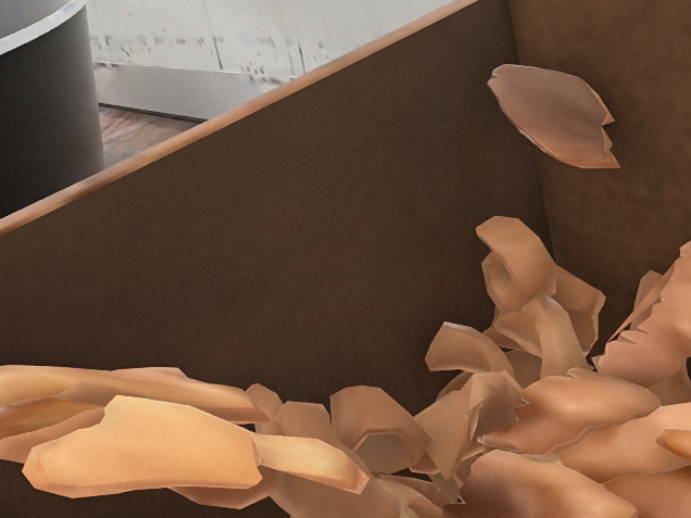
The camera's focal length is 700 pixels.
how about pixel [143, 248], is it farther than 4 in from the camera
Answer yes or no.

Yes

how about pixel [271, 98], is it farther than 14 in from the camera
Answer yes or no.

No

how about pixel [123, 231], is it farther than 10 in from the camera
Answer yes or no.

No

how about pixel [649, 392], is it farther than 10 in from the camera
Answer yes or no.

No

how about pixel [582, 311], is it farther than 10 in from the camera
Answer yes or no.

No

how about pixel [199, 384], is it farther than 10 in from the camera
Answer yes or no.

No

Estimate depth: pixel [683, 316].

7.7 in

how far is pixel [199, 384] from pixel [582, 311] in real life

5.2 in

